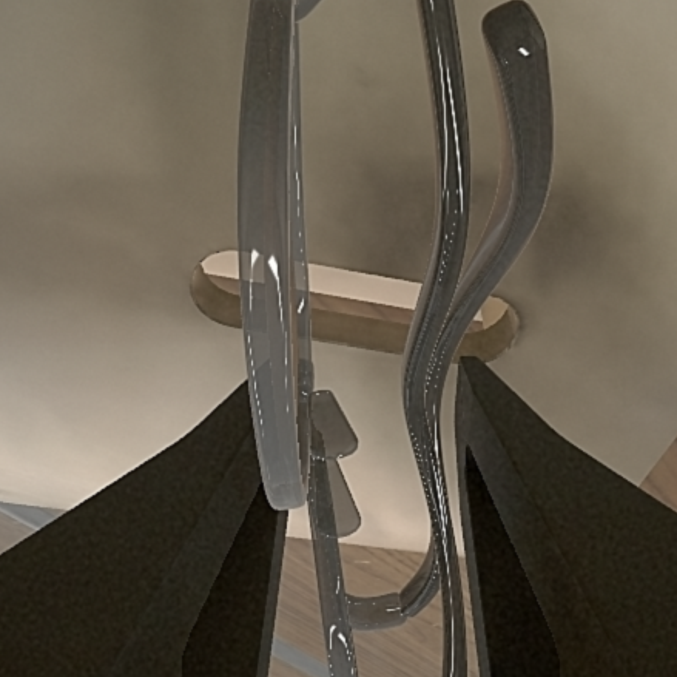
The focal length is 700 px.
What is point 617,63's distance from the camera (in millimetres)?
97

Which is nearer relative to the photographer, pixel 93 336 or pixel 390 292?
pixel 93 336

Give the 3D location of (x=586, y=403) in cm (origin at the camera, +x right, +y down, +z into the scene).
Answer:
(5.1, 1.3, 14.2)

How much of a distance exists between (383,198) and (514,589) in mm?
62

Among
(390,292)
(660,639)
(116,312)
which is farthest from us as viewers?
(390,292)

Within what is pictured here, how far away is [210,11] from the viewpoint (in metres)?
0.095

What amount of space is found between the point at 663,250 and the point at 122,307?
0.095 m

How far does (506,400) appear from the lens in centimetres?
9.2

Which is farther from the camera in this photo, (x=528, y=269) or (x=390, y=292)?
(x=390, y=292)

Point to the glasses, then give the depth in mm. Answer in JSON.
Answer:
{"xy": [270, 276], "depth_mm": 55}

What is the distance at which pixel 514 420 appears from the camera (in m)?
0.085

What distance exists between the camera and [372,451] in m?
0.153

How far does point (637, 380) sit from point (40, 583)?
0.382ft

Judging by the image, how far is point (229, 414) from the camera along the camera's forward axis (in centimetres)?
8.9

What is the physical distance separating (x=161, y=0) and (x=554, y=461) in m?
0.077

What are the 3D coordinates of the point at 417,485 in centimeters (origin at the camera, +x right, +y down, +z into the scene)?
(1.8, 3.3, 16.1)

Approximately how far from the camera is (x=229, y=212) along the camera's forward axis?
11.5 cm

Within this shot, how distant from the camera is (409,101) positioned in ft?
0.334
